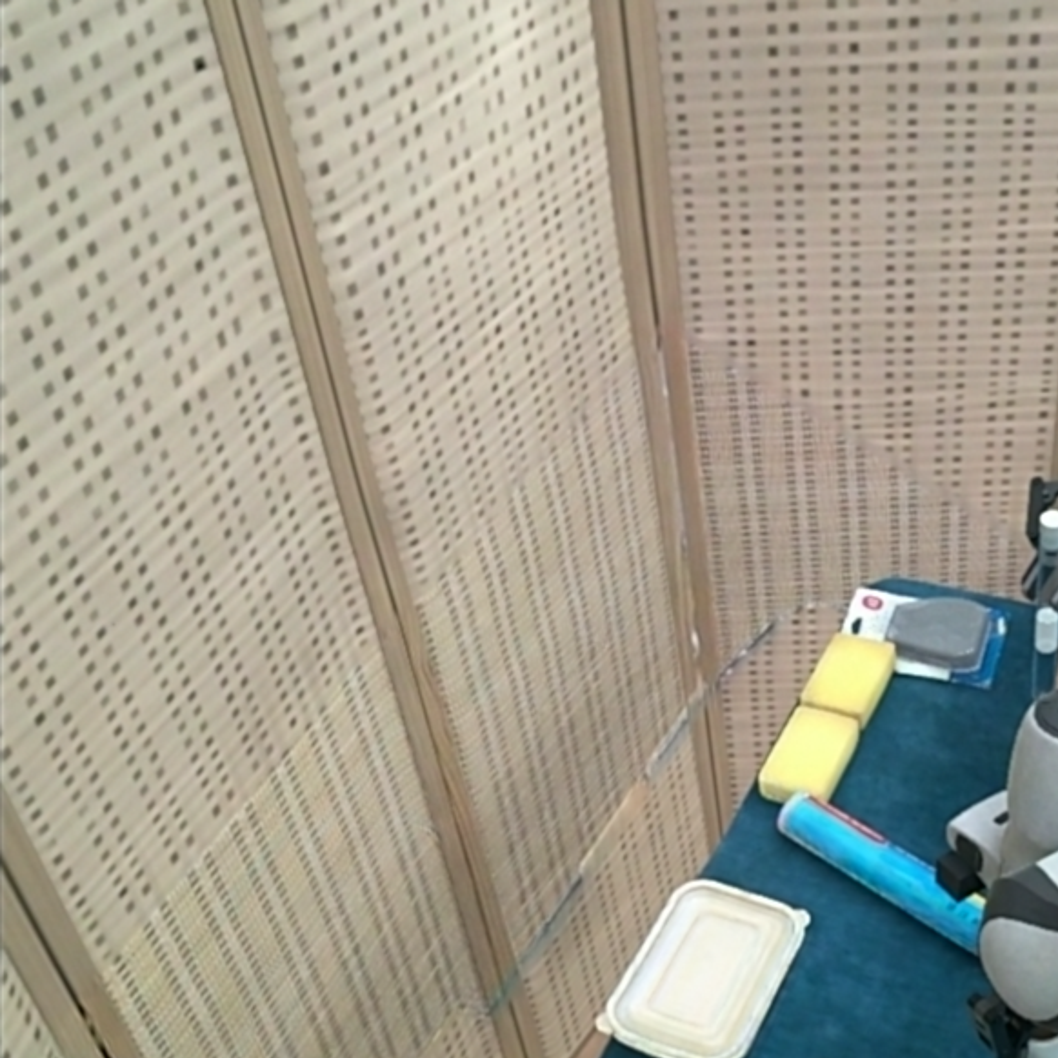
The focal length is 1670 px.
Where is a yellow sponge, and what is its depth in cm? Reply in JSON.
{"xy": [860, 686], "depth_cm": 170.3}
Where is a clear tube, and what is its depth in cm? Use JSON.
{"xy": [1046, 657], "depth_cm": 145.7}
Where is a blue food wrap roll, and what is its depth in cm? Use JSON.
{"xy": [915, 886], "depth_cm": 150.0}
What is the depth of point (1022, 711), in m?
1.709
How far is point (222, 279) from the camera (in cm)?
134.2
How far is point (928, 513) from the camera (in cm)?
209.9
